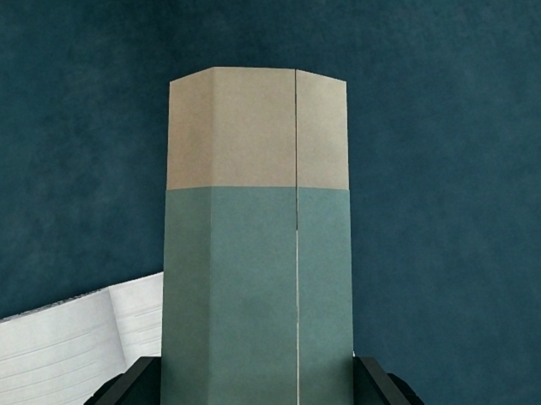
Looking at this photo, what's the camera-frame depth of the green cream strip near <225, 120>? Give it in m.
0.087
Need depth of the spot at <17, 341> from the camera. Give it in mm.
162
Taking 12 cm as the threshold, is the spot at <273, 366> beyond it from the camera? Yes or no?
no
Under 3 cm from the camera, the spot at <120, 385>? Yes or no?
no
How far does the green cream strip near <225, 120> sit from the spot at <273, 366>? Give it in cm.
8.0
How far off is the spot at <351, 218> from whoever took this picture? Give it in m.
0.189
